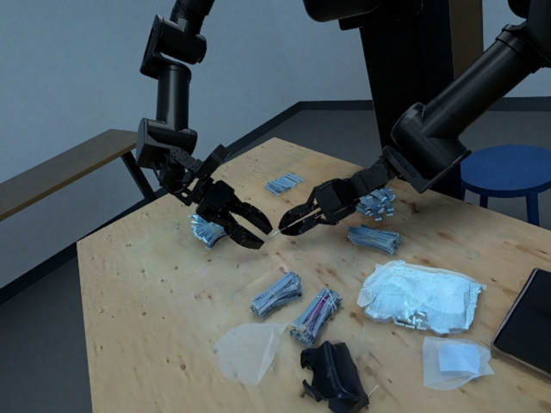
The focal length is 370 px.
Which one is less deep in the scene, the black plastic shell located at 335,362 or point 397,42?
the black plastic shell located at 335,362
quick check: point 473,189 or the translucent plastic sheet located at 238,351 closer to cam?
the translucent plastic sheet located at 238,351
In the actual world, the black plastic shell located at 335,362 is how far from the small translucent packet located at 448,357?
roughly 6.0 inches
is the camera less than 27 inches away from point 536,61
yep
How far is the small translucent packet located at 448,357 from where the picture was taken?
roughly 19.3 inches
